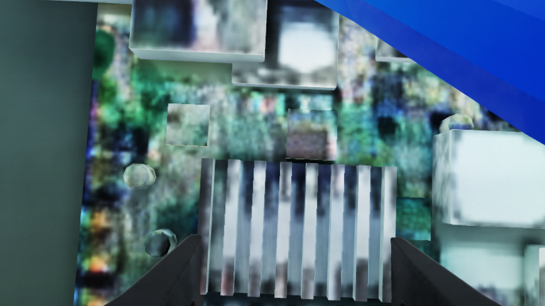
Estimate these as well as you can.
The depth of pixel (156, 194) is 11.9cm.
The Euclidean distance from pixel (156, 194) to pixel (337, 174) measures 4.4cm.
A string stretched from pixel (86, 115) to pixel (377, 288) would measure 9.1cm.
Along the viewing axis, pixel (9, 21) lies beyond pixel (315, 249) by 3.0cm.
From the viewpoint of this photo, pixel (377, 288) is 11.1cm away.
From the viewpoint of this photo, pixel (518, 167) is 10.6cm away.
